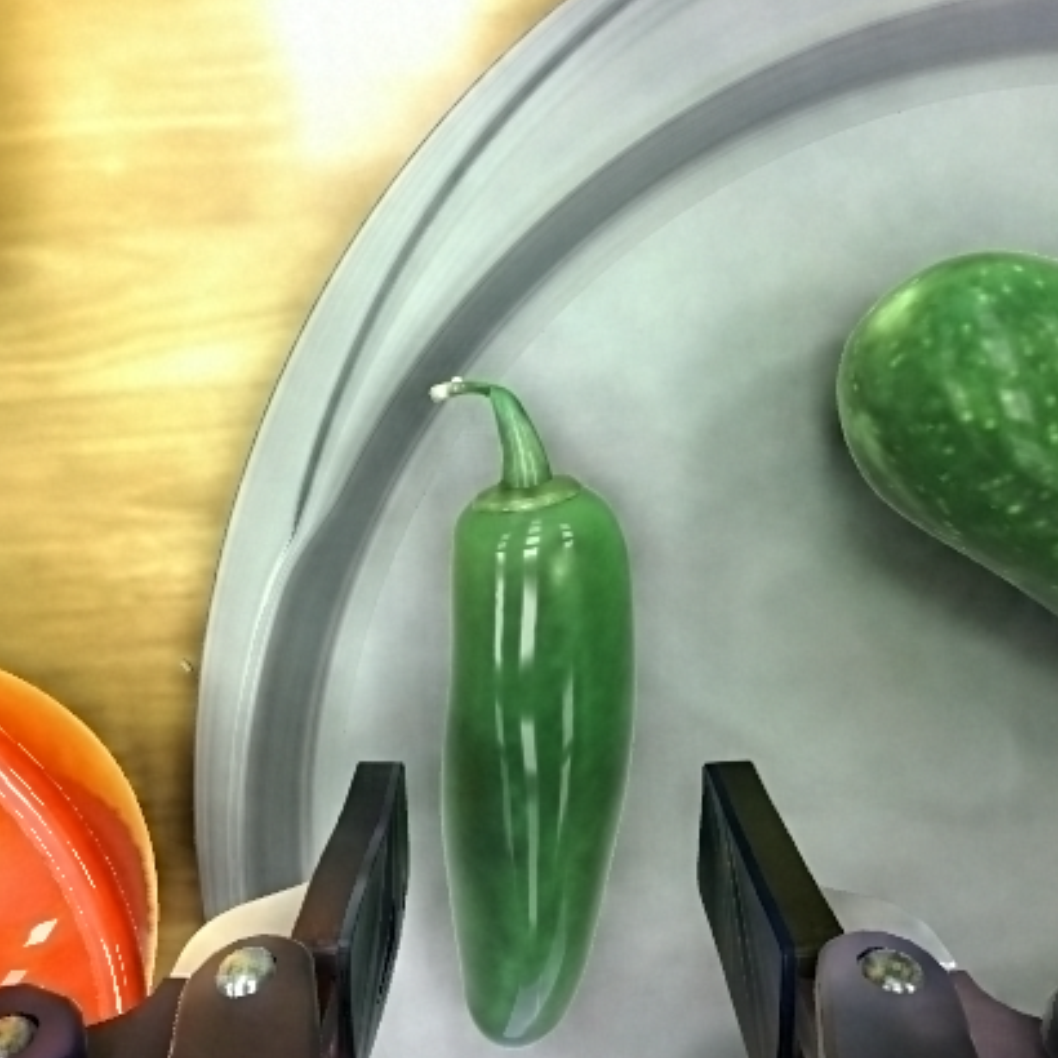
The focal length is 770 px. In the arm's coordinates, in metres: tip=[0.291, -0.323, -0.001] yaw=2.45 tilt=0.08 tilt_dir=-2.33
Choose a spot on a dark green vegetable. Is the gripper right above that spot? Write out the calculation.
Dark green vegetable: at (550, 581)
Going straight down, the gripper lands at: (547, 809)
Error right in the picture ≈ 0.000 m
Error up in the picture ≈ 0.036 m
Picture right, in the arm's axes = (cos(yaw), sin(yaw)) = (cos(2.45), sin(2.45)) = (-0.770, 0.638)
Picture up, in the arm's axes = (-sin(yaw), cos(yaw)) = (-0.638, -0.770)
Move = error right × picture right + error up × picture up = 0.000 × (-0.770, 0.638) + 0.036 × (-0.638, -0.770) = (-0.023, -0.028) m
New position = tip + move = (0.291, -0.323) + (-0.023, -0.028) = (0.268, -0.351) m
Distance to move = √((-0.023)² + (-0.028)²) = 0.036 m
Lined up (within 0.02 m)? 0.036 ≥ 0.02, so no
